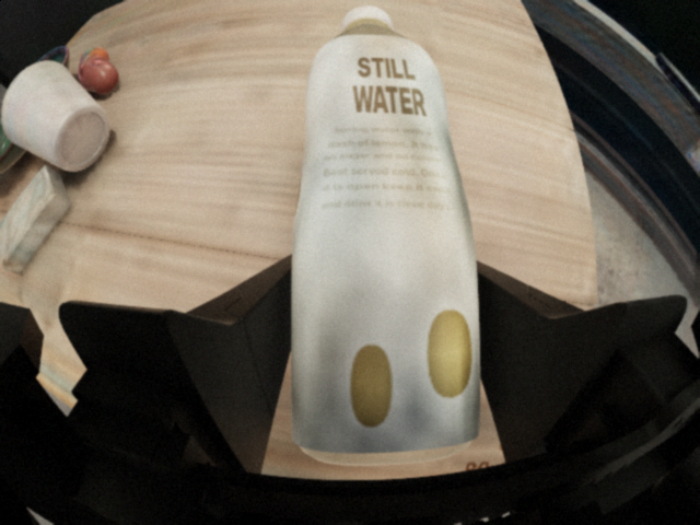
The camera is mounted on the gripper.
Find the real distance, not the image one, between the water bottle near x=383, y=235 and the white cup near x=50, y=118. Report lengths in cm. Roughly is fine. Return JSON.
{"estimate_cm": 27}

the water bottle near x=383, y=235 vs the point at x=131, y=199, which is further away
Return JSON.
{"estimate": "point at x=131, y=199"}

What's the z-distance of the white cup near x=50, y=118 from the camera (cm)? Roughly is fine. Return JSON.
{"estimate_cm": 13}

Report the depth value at the point at x=236, y=33. Report lengths in cm. Roughly is fine. Return JSON.
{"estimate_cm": 23}

What's nearer the camera in this picture, the point at x=111, y=348 or the beige rectangular block near x=43, y=191? Return JSON.
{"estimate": "point at x=111, y=348"}

Does the gap between the lens and the point at x=412, y=91 exceed 20 cm? Return JSON.
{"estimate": false}

Please tell me the depth of the point at x=28, y=280 as seen from the camera. Report lengths in cm. Roughly is fine. Return JSON.
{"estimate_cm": 17}

